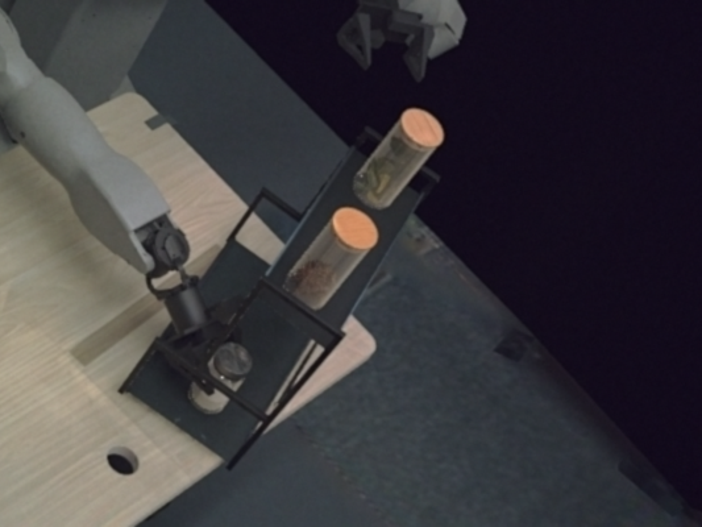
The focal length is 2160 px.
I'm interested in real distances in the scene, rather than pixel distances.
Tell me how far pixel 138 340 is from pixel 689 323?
1.380 m

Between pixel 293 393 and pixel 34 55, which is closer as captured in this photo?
pixel 293 393

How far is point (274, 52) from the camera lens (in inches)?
187.00

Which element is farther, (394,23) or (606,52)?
(606,52)

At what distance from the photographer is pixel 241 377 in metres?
3.148

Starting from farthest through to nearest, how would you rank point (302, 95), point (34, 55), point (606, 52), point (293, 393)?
point (302, 95), point (606, 52), point (34, 55), point (293, 393)

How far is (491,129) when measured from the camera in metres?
4.478

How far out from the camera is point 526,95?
439.2cm

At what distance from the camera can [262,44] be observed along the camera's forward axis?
4761 millimetres

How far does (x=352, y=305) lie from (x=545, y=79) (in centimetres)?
141.5

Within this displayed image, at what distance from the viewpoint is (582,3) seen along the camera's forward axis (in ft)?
13.864

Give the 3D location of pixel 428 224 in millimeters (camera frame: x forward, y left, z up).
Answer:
(4679, -168, 84)

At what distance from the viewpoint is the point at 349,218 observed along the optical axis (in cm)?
292.7

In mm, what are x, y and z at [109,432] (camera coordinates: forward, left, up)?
(3128, 349, -245)

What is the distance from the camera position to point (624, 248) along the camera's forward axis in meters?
4.294

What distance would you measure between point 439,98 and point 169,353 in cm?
157.5

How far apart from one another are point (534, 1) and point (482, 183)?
0.442 m

